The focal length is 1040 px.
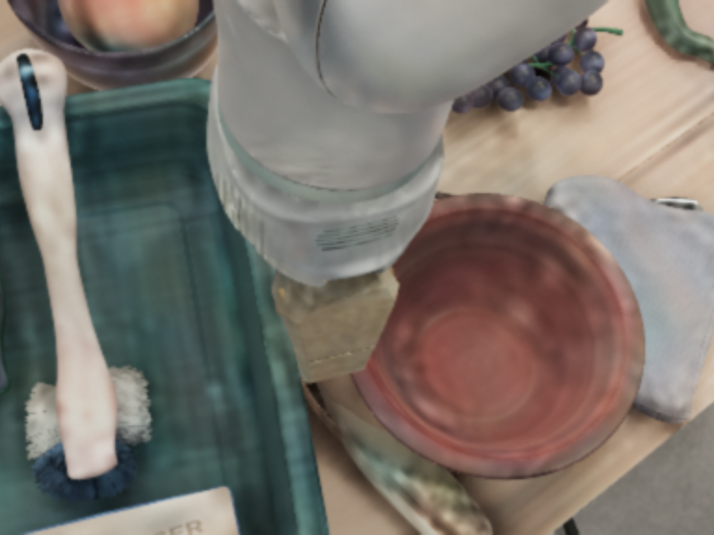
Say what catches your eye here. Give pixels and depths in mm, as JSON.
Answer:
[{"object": "green curved vegetable", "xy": [664, 25], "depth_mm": 720}, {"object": "white brush", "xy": [93, 459], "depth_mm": 552}, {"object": "dark purple grapes", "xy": [536, 90], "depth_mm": 687}]

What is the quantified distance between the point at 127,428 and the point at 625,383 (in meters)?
0.272

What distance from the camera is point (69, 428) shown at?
1.819 feet

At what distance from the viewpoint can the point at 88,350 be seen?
0.564 metres

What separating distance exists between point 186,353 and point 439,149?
0.946 ft

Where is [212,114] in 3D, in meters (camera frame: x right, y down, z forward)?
(-0.052, -0.055, 0.377)

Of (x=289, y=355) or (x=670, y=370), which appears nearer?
(x=289, y=355)

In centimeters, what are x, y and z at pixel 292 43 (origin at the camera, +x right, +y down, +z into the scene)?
(-1.6, -5.6, 26.1)

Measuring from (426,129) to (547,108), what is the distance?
38.6 centimetres

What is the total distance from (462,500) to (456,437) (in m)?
0.039

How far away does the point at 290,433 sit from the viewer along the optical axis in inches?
21.34

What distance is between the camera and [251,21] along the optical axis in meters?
0.293

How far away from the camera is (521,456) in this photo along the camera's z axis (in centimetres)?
54.1

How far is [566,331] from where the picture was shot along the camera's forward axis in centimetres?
61.6

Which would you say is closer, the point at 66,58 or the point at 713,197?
the point at 66,58

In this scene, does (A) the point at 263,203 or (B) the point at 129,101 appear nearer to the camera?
(A) the point at 263,203

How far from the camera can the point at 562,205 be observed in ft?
2.149

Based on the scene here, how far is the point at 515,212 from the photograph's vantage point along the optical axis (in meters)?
0.593
